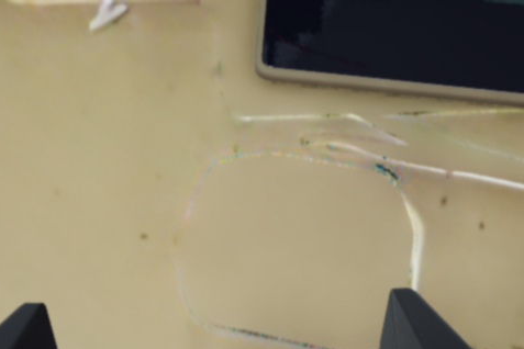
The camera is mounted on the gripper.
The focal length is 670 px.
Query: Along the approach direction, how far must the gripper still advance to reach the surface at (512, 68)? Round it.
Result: 21 cm.
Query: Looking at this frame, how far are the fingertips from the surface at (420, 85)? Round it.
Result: My estimate: 23 cm.
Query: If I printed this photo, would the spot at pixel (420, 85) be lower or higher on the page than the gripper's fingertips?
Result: The spot at pixel (420, 85) is higher in the photo.
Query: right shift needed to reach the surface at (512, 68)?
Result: yes
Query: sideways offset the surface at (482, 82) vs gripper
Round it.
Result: From here, 11 cm right.
